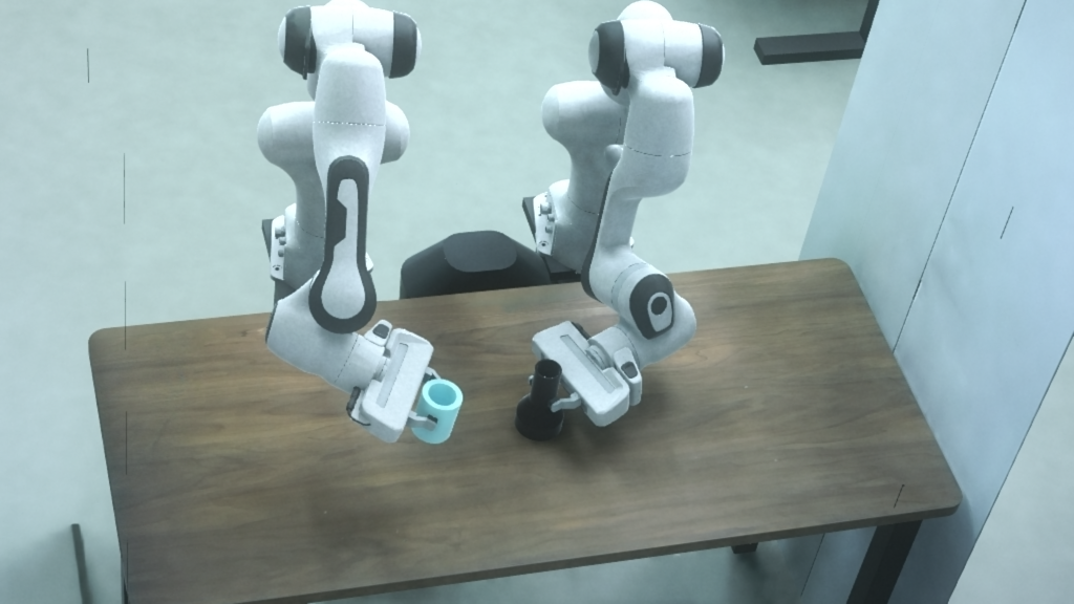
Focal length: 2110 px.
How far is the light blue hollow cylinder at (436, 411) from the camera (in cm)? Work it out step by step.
Real span ~ 6.3 cm
Edge pixels: (417, 405), (456, 417)
Span in pixels = sqrt((456 - 417)**2 + (417 - 405)**2) = 41 px
Depth = focal length * real span / span in pixels = 2110 * 6.3 / 41 = 324.2 cm
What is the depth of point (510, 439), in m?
3.457
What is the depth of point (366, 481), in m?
3.356
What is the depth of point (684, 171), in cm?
334.9
